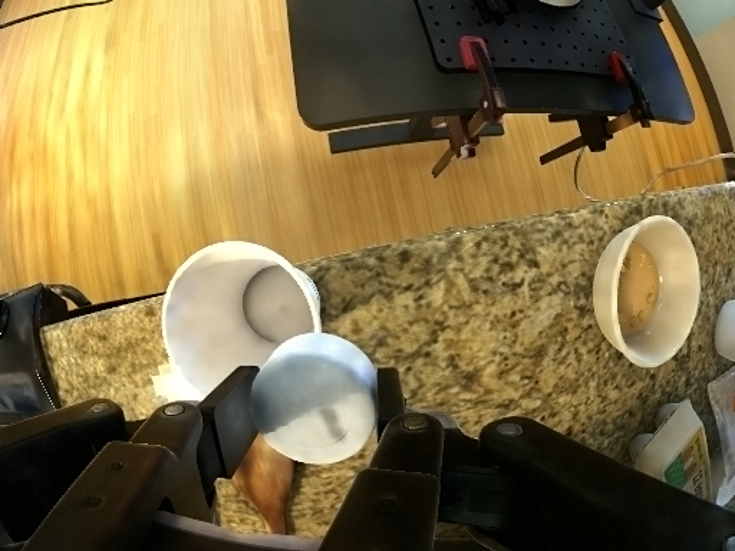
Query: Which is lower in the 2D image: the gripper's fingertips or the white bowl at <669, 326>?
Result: The gripper's fingertips.
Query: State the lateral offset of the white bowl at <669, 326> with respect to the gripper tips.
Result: Right: 309 mm.
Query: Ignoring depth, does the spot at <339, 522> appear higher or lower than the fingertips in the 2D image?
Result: Lower.
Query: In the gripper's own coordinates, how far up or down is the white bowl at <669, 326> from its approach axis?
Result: Down: 18 mm.
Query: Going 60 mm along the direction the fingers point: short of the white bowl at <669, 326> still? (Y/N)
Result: Y.
